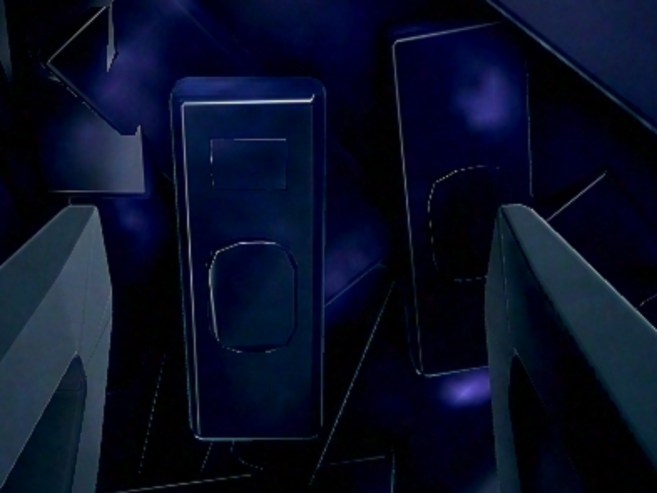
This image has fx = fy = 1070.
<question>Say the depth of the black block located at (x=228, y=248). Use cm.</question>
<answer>Somewhere near 12 centimetres.</answer>
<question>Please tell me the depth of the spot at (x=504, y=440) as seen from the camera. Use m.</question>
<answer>The spot at (x=504, y=440) sits about 0.10 metres away.</answer>
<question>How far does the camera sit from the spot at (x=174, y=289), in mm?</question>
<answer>Close to 131 millimetres.</answer>
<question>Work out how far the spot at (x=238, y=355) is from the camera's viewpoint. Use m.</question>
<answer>Its depth is about 0.12 metres.</answer>
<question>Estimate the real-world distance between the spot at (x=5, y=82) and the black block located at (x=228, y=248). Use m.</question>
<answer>I get 0.03 metres.</answer>
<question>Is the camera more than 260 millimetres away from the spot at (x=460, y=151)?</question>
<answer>No.</answer>
